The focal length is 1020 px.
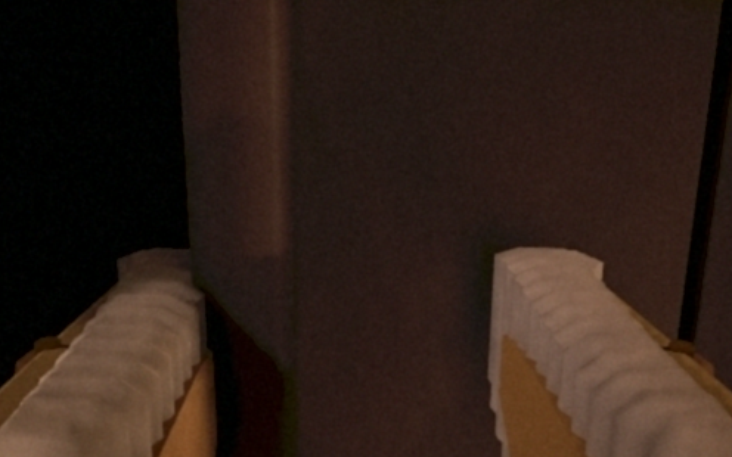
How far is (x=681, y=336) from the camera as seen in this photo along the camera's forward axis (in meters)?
0.359

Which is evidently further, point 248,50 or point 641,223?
point 641,223

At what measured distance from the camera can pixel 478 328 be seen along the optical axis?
0.555 feet

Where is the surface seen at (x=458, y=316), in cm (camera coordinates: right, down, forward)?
(1.5, 1.4, 16.3)

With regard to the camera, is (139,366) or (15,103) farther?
(15,103)

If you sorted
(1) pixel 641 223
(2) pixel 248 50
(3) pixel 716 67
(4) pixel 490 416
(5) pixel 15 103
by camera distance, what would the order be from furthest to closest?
(5) pixel 15 103 > (3) pixel 716 67 > (1) pixel 641 223 > (4) pixel 490 416 > (2) pixel 248 50

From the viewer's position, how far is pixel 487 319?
17.1cm

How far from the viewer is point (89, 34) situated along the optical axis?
33.1 centimetres

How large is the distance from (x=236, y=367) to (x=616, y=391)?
5.8 cm

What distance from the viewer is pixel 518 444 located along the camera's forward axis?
13.6 cm

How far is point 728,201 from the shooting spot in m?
0.348

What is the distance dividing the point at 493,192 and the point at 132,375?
7.7 cm

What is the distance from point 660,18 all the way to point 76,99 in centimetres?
21.7

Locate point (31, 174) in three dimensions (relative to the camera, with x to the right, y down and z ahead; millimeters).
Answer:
(-125, -20, 378)

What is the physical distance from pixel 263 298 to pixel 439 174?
0.034 meters

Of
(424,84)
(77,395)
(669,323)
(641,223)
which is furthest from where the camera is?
(669,323)

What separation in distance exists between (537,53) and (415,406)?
59 mm

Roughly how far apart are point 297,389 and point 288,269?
18mm

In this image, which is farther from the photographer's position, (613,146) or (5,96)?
(5,96)

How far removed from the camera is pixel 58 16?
33.9 centimetres

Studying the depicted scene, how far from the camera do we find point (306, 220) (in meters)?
0.127

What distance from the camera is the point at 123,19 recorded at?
1.041ft

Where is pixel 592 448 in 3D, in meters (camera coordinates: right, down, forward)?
(0.022, 0.022, 0.100)
